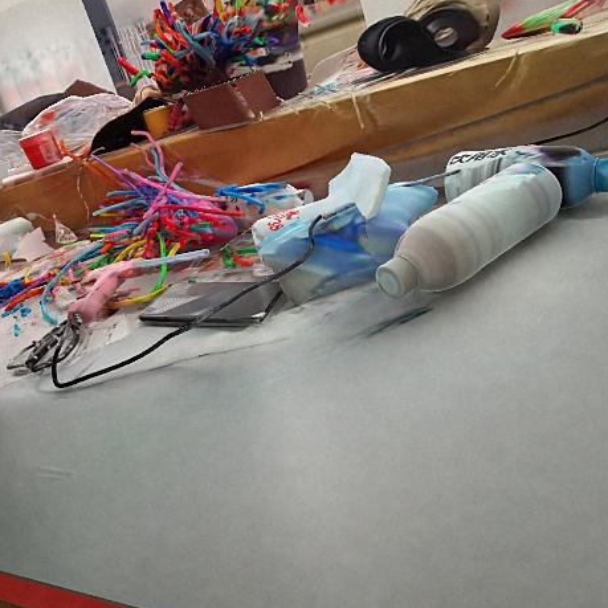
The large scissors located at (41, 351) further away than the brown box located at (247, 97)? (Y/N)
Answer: N
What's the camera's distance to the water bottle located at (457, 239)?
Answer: 0.408 m
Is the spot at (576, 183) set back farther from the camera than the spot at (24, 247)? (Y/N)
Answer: N
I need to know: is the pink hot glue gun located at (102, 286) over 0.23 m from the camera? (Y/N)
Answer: Y
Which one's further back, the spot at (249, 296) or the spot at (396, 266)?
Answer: the spot at (249, 296)
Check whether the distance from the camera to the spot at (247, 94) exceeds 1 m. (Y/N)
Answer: N
